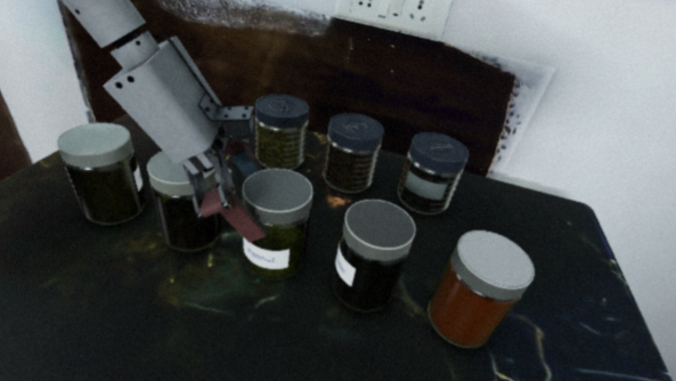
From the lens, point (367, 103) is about 85 centimetres away.
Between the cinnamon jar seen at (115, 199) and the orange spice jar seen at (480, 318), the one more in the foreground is the orange spice jar.
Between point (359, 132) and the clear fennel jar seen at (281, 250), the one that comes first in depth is the clear fennel jar seen at (281, 250).
